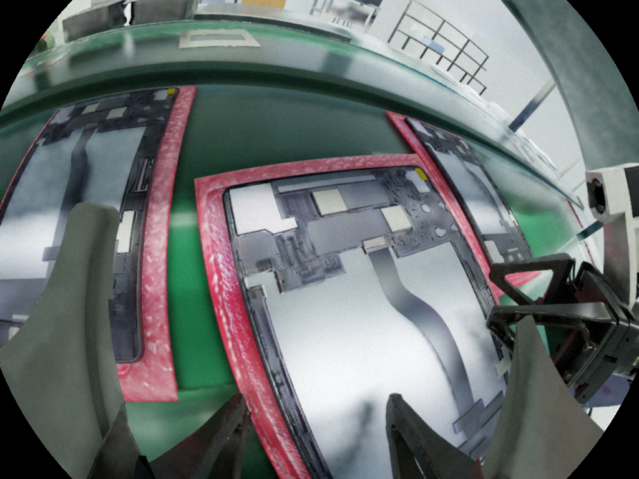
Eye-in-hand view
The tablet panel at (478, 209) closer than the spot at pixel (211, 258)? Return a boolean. false
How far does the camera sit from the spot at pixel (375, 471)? 7.8 centimetres
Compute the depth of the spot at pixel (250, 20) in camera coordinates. 37.0 centimetres
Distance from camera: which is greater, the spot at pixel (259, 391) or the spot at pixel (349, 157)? the spot at pixel (349, 157)
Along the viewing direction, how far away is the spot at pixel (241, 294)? 11.4 centimetres
